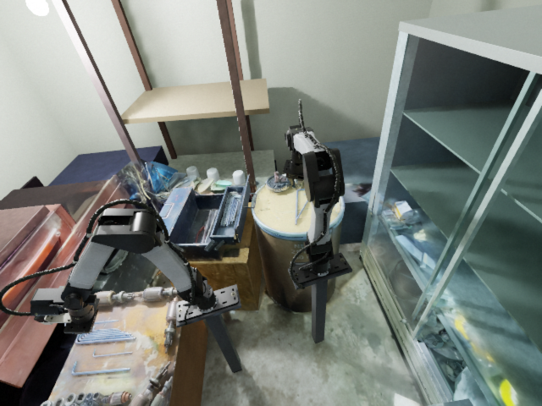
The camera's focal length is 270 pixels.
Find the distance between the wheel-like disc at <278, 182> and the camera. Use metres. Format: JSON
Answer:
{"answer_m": 1.27}
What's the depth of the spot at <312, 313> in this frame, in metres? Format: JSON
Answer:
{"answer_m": 1.16}
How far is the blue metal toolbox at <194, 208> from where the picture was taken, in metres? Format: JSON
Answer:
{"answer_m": 1.44}
